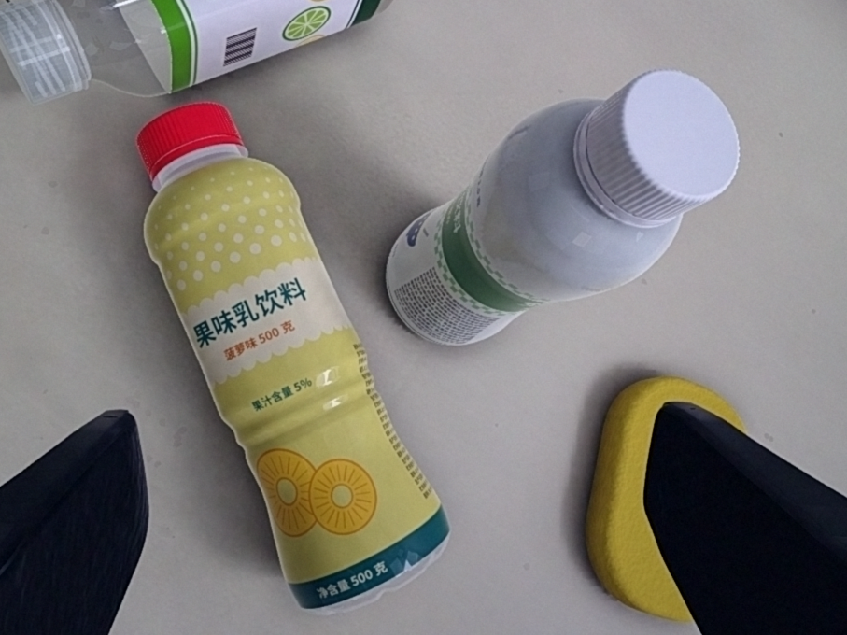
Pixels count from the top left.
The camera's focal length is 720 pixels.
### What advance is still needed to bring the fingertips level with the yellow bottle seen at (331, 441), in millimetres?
Roughly 113mm

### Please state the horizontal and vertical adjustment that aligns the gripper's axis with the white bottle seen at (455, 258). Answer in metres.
Right: 0.028m, down: 0.023m

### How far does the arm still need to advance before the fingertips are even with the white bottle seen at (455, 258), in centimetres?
Roughly 15.1cm

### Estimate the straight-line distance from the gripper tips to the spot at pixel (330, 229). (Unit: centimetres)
Roughly 22.7cm

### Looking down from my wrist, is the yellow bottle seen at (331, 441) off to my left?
Yes

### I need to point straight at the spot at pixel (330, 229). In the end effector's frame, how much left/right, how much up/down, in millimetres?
Left: 23mm, down: 35mm

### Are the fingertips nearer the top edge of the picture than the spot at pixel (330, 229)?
No

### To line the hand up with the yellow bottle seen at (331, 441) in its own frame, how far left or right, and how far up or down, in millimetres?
Left: 19mm, down: 77mm

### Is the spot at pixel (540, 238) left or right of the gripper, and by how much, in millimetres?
Right: 47mm

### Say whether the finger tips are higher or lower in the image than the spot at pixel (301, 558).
Higher

